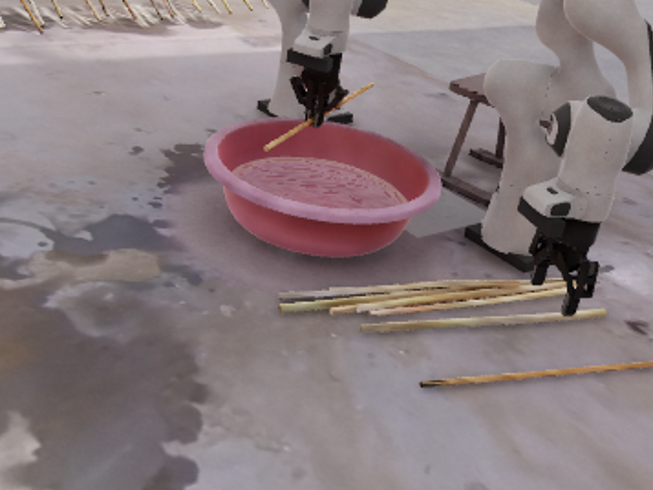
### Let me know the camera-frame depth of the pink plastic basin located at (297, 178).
approx. 7.0 ft

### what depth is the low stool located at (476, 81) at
approx. 7.8 ft

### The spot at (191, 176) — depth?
approx. 7.2 ft

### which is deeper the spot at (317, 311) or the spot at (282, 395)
the spot at (317, 311)

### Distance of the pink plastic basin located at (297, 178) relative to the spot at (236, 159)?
approx. 0.5 ft

